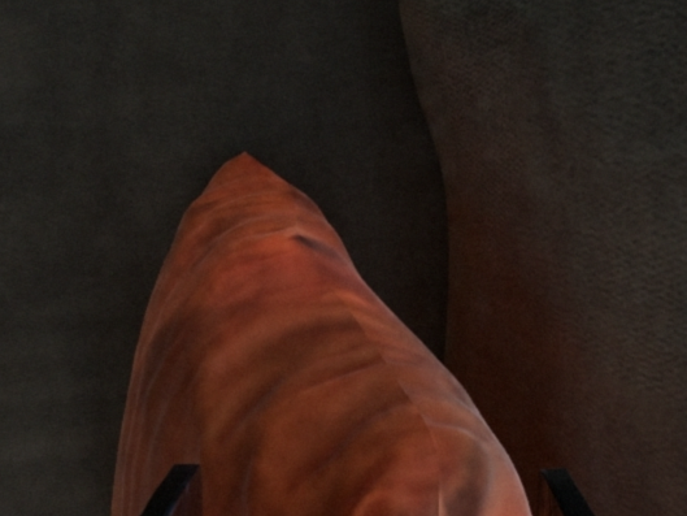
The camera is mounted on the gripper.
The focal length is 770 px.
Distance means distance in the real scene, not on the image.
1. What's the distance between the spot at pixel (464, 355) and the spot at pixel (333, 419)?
Somewhere around 227 mm.
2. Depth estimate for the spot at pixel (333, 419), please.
The depth is 237 mm.
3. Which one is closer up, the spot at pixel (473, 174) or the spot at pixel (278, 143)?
The spot at pixel (473, 174) sits closer.
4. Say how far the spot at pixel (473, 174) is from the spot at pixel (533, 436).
I'd say 132 mm.
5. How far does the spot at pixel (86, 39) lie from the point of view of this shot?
Roughly 531 mm from the viewpoint.
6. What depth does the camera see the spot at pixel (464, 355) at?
That's 451 mm.
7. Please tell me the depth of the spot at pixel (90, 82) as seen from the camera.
Roughly 534 mm.
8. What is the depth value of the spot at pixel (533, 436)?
It's 367 mm away.
